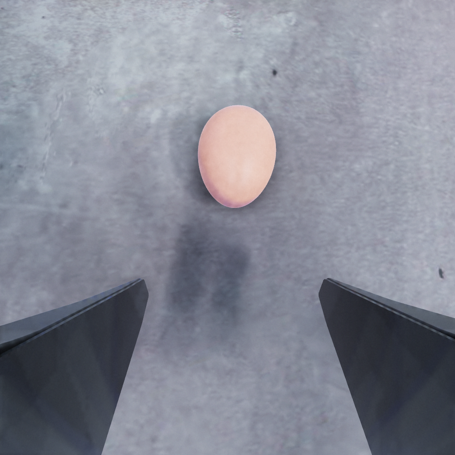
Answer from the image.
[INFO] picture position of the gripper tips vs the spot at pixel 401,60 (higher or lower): lower
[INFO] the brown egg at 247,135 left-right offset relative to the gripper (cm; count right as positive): 0.7
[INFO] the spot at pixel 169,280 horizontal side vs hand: left
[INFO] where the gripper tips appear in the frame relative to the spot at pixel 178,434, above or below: above
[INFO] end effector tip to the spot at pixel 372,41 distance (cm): 20.0
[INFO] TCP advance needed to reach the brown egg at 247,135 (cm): 5.7
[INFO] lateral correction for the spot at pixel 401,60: right
